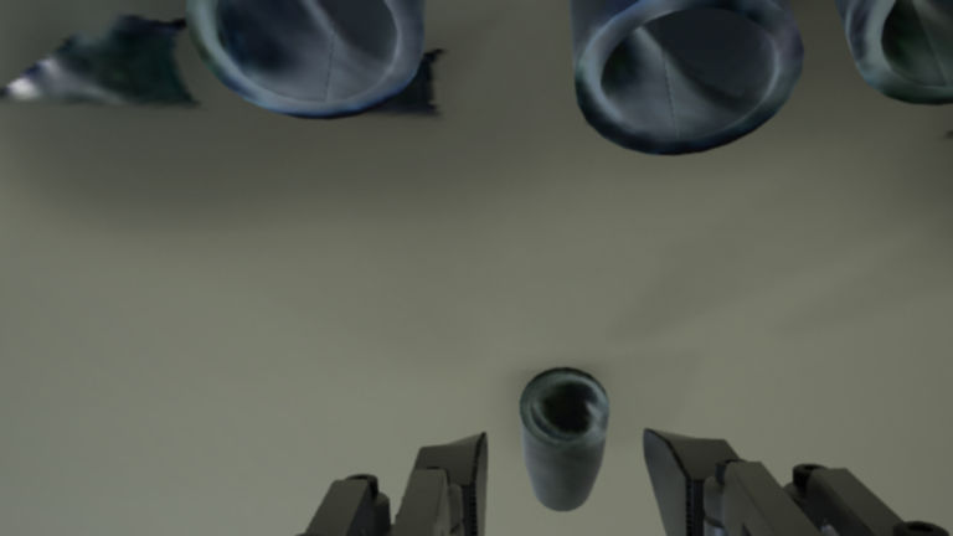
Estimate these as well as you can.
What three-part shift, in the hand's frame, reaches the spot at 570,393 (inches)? About 0 inches to the right, 0 inches up and 1 inch forward.
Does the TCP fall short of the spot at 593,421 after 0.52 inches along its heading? Yes
